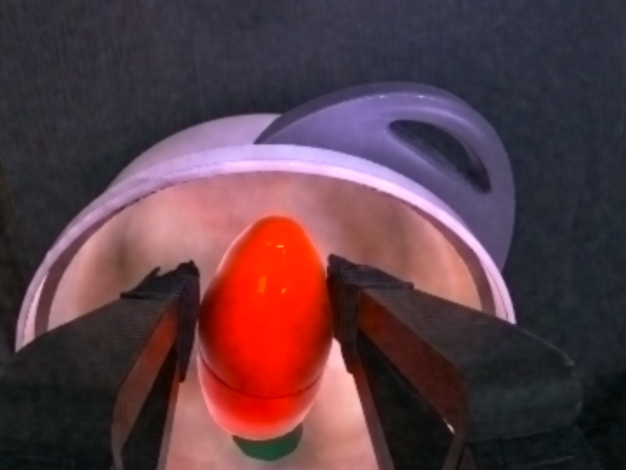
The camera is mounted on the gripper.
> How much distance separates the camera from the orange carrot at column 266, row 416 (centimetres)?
14.1 cm
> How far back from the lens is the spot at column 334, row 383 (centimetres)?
19.1 cm
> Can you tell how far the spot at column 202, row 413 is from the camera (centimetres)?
18.2 cm
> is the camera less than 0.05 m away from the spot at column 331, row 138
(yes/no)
No
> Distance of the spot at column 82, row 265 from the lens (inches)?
5.7 in
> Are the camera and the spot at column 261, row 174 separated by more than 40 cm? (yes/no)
No
